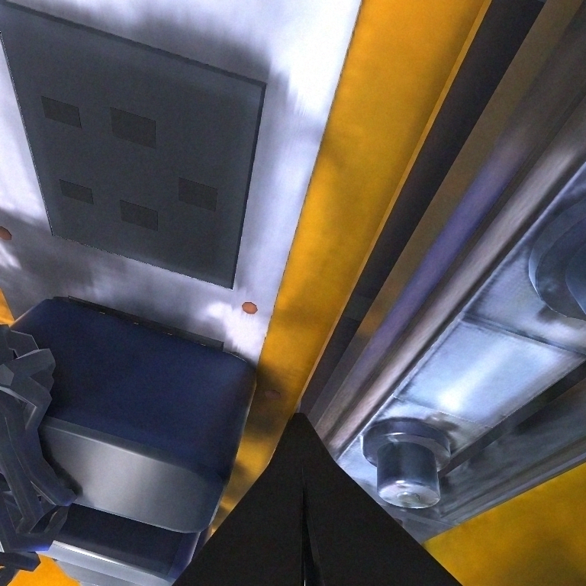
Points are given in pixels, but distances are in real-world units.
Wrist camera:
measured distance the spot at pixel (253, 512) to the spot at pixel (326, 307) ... 4.0 centimeters
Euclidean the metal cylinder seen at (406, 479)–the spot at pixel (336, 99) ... 33.4 centimeters
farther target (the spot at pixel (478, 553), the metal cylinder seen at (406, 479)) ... The metal cylinder seen at (406, 479)
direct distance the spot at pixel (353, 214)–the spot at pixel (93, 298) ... 6.5 centimeters
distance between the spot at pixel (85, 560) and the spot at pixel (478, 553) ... 23.4 centimeters
